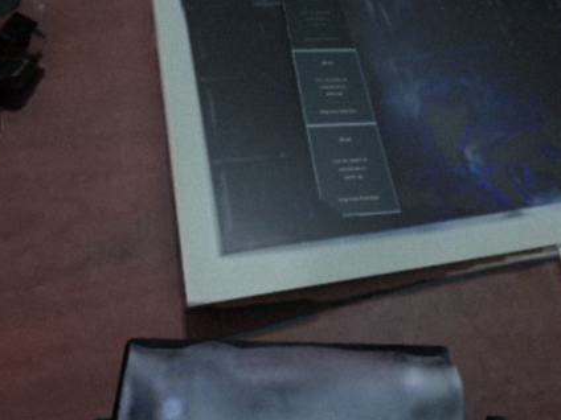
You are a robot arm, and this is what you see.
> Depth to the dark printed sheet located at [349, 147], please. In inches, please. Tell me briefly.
Looking through the camera, the dark printed sheet located at [349, 147] is about 8.2 inches away.
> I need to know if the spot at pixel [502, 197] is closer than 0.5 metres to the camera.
Yes
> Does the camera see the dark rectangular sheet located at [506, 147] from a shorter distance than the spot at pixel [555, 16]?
Yes
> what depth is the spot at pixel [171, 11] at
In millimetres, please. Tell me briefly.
In this image, the depth of the spot at pixel [171, 11] is roughly 241 millimetres.
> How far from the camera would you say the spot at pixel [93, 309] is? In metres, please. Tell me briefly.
The spot at pixel [93, 309] appears at a camera distance of 0.187 metres.
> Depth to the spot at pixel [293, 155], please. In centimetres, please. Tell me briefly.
The depth of the spot at pixel [293, 155] is 20.6 centimetres.
